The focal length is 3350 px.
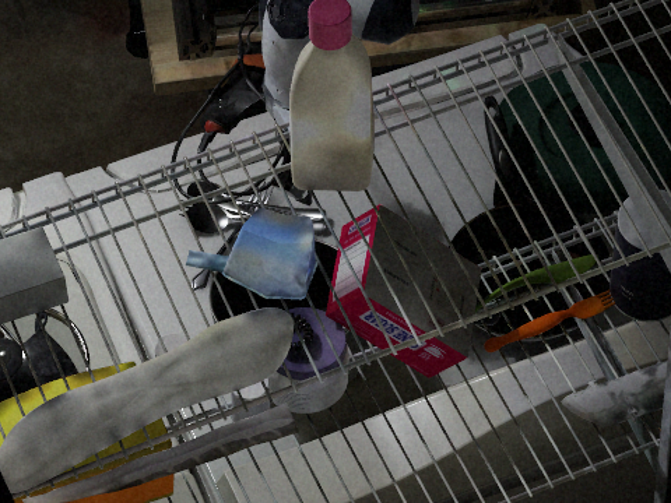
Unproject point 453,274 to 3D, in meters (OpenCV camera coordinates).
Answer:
(0.128, 0.025, 3.649)

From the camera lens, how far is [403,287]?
11.778 ft

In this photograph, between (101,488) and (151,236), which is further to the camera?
(151,236)

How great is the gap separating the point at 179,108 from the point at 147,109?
0.052m

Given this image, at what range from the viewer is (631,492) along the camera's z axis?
4068mm

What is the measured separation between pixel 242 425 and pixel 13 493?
229 millimetres

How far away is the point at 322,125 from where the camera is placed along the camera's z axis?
3251mm

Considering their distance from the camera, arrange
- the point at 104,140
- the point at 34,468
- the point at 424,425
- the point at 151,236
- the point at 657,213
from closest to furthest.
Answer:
the point at 34,468, the point at 657,213, the point at 424,425, the point at 151,236, the point at 104,140

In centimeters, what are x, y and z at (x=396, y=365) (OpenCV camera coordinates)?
(7.3, 13.7, 403.9)

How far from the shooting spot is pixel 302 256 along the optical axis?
324.5 cm

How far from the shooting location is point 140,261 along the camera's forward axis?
413.9 centimetres

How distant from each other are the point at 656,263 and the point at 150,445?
0.702 meters

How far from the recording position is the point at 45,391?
11.459 feet

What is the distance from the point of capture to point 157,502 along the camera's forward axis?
149.93 inches

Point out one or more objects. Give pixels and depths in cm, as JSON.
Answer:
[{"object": "long whitish-grey slab", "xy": [238, 345], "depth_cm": 320.5}, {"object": "blue scoop", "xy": [273, 266], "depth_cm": 324.9}]

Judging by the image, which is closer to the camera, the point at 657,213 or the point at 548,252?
the point at 657,213

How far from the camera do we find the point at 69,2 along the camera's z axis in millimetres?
5597

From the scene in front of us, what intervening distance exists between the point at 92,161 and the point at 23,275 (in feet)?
7.130
